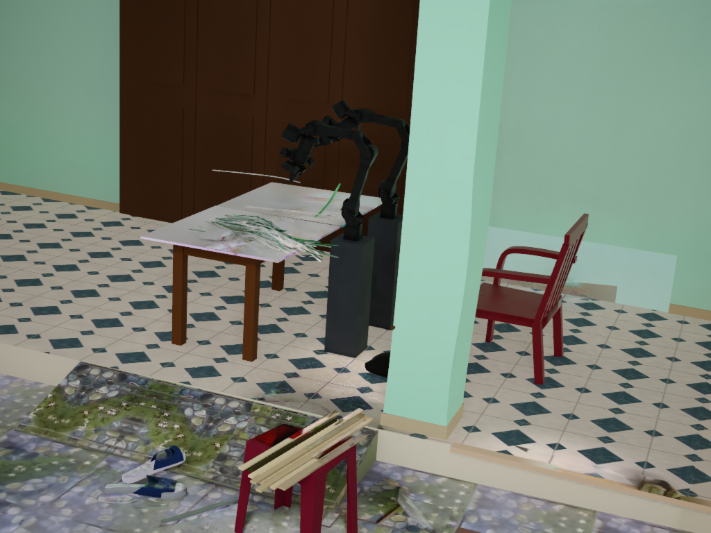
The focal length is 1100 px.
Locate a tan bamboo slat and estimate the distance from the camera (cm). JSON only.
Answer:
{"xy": [355, 420], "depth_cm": 350.2}

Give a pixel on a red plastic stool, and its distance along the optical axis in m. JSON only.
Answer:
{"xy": [310, 493], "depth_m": 3.190}

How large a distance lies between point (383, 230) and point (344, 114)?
0.543 metres

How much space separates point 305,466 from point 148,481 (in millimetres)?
669

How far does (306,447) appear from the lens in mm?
3295

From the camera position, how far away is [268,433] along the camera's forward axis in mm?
3406

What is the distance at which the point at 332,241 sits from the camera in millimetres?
4512

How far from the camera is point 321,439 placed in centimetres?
335.2

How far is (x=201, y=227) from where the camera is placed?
4.558m

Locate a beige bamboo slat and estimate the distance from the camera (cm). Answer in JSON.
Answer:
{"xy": [285, 443], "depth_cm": 329.0}

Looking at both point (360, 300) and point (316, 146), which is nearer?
point (360, 300)

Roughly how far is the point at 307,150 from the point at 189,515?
1.635 m

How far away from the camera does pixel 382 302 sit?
16.327 ft

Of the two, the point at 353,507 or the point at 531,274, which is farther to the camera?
the point at 531,274

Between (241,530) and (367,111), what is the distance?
6.925 feet

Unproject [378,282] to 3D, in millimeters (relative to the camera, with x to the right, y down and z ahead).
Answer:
(101, 70, 4959)

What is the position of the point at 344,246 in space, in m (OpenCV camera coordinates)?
(-0.044, -0.081, 4.497)

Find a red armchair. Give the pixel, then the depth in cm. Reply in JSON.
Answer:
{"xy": [509, 306], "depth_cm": 458.9}

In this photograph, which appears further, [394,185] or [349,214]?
[394,185]

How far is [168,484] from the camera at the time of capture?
3605 mm

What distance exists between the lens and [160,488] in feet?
11.768

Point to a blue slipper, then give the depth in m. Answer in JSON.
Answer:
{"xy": [171, 460], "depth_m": 3.756}
